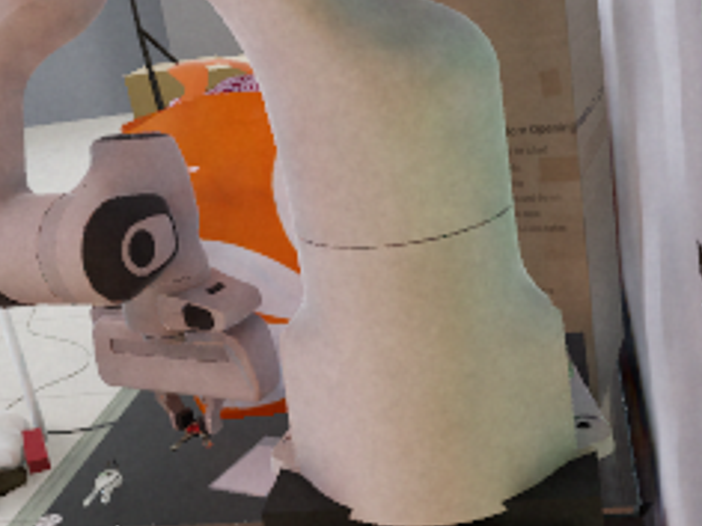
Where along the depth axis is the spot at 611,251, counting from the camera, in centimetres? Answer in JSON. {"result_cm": 109.7}
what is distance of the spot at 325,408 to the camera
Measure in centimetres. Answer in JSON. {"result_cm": 52.6}
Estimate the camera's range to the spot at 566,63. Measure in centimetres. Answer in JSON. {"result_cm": 91.3}
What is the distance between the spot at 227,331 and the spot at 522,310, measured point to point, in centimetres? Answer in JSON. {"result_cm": 47.0}
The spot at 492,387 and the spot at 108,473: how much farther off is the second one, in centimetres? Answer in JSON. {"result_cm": 53.5}
